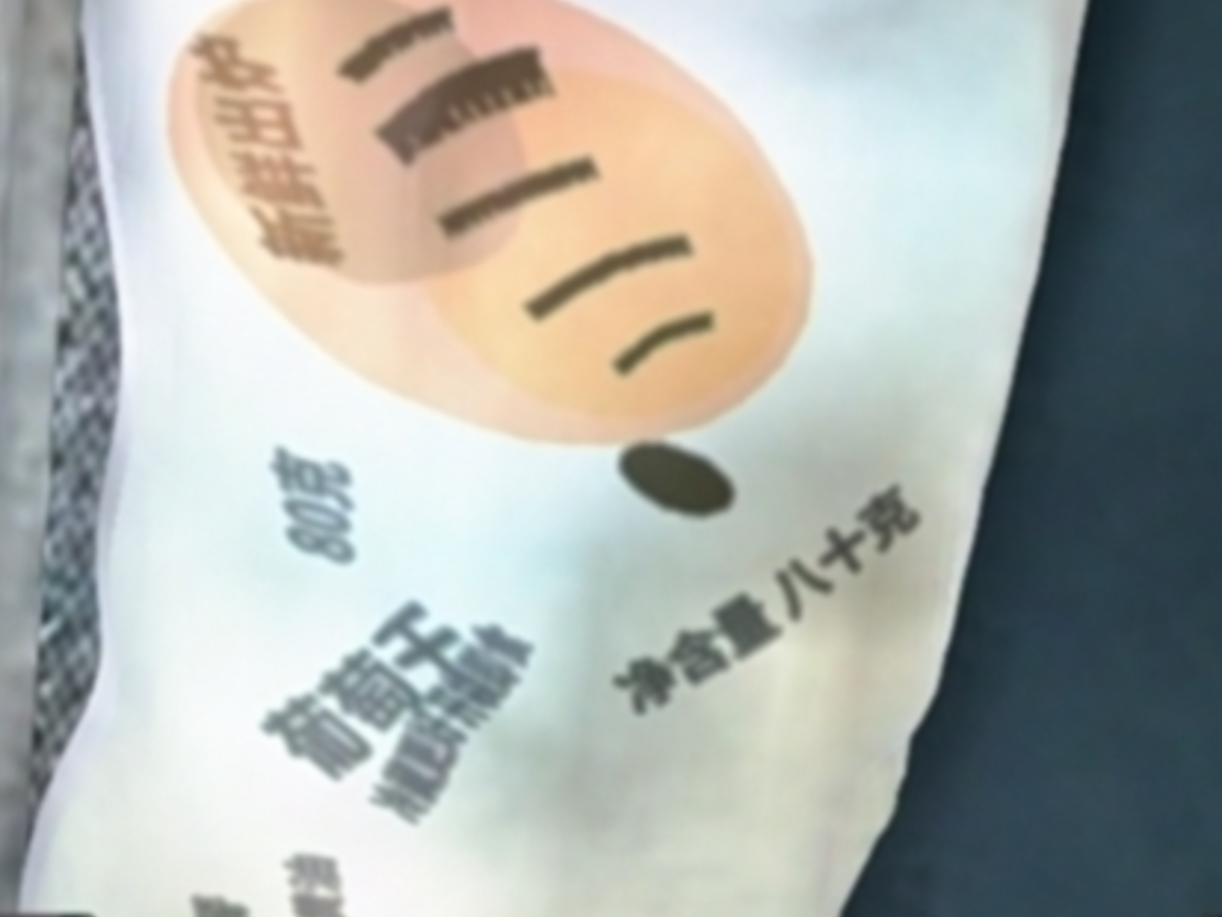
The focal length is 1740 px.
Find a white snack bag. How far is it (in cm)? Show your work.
Position in the image: (581, 513)
Edge pixels: (103, 483), (972, 539)
Size in pixels = √((972 - 103)² + (539 - 483)²) = 871 px
True size ≈ 8.8 cm
Depth = focal length × true size / size in pixels = 1740 × 8.8 / 871 = 17.6 cm
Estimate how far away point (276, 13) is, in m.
0.17
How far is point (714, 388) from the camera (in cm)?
16.2
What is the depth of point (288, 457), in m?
0.17
